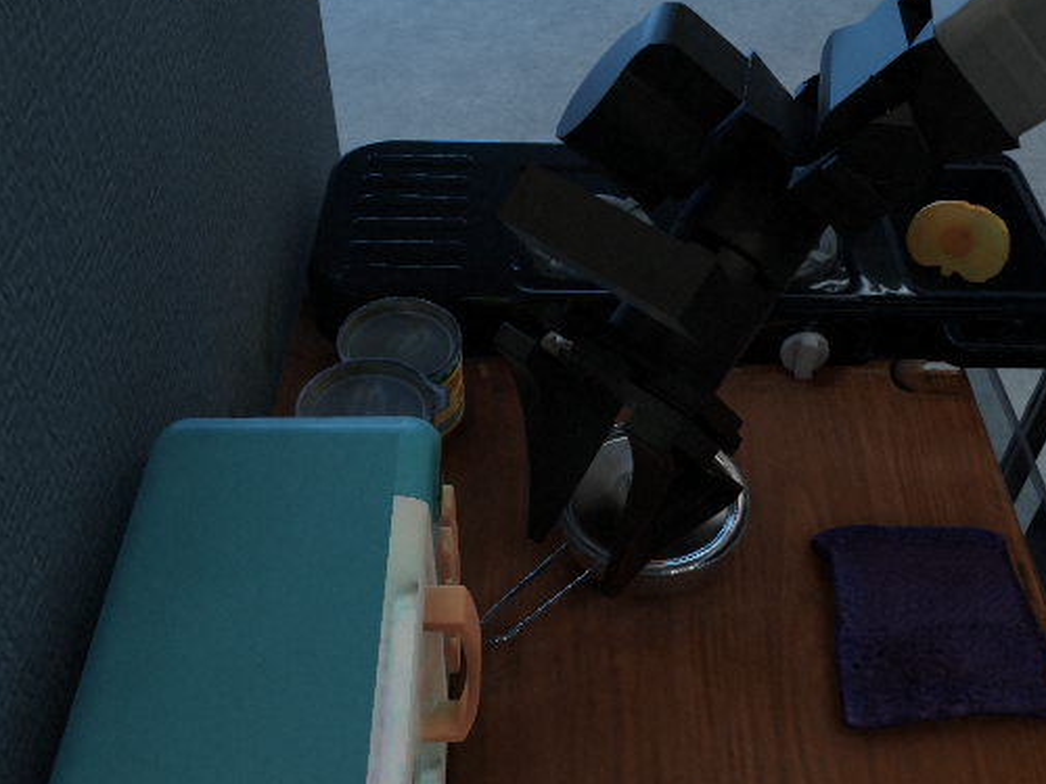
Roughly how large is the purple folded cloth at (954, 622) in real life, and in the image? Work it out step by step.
Real size ≈ 10.4 cm
Endpoints: (834, 628), (1037, 619)
Apparent size = √((1037 − 834)² + (628 − 619)²) = 203 px
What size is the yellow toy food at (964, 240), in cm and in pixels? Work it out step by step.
Real size ≈ 6.3 cm
Endpoints: (910, 223), (1007, 255)
Apparent size = √((1007 − 910)² + (255 − 223)²) = 102 px
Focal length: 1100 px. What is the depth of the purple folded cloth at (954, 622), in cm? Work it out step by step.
Distance from the camera = focal length × real size ÷ apparent size = 1100 × 10.4 ÷ 203 = 56.4 cm
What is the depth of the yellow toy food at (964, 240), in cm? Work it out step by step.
Distance from the camera = focal length × real size ÷ apparent size = 1100 × 6.3 ÷ 102 = 67.9 cm
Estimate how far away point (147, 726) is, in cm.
32.8
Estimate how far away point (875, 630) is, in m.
0.525
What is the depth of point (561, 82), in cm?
223.5
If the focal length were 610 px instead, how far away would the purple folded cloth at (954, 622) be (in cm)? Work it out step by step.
Distance from the camera = focal length × real size ÷ apparent size = 610 × 10.4 ÷ 203 = 31.3 cm
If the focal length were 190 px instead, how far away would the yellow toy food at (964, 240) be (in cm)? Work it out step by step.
Distance from the camera = focal length × real size ÷ apparent size = 190 × 6.3 ÷ 102 = 11.7 cm
